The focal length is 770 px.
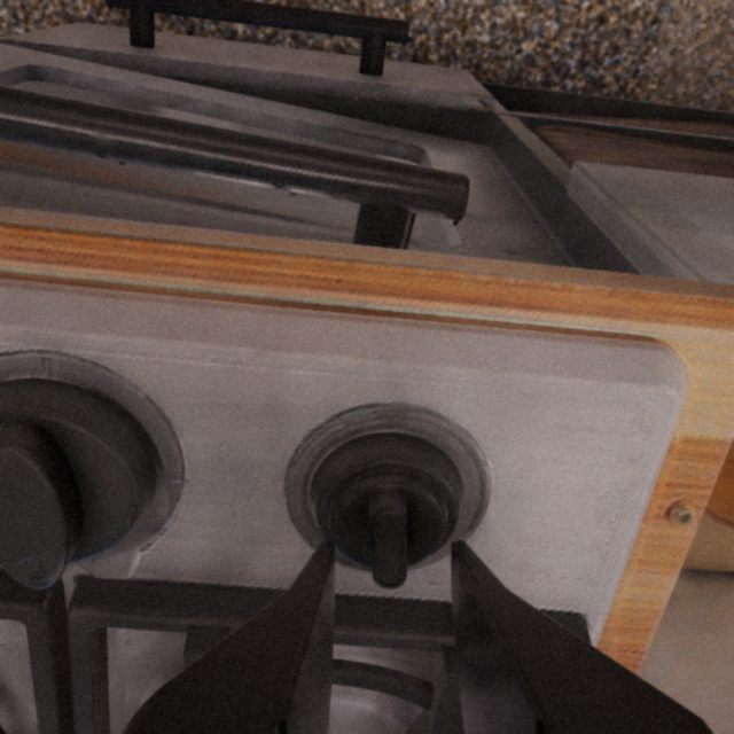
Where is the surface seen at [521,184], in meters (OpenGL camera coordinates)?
(0.082, 0.097, -0.406)

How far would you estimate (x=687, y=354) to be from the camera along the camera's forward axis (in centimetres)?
18.4

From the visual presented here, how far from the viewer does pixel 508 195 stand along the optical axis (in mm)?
379

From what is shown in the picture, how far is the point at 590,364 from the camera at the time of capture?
0.174 meters

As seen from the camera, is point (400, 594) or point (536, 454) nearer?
point (536, 454)

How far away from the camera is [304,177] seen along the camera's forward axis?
0.717 ft

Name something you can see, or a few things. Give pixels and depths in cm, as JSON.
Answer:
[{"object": "oven door", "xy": [119, 47], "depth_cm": 50.2}, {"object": "stove knob", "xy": [387, 532], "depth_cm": 16.5}]

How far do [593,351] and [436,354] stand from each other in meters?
0.036

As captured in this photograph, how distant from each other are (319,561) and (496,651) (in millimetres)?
44

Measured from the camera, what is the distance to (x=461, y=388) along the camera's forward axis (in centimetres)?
17.4

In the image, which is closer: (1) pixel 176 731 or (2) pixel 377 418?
(1) pixel 176 731

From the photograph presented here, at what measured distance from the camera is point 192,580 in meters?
0.200

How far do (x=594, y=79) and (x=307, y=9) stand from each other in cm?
27.7

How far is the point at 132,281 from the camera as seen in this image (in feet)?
0.573

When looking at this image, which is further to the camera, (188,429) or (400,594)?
(400,594)

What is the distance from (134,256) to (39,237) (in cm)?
2.1

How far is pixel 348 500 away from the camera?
0.170 metres

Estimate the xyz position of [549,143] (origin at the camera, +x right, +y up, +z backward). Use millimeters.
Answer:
(109, 133, -458)
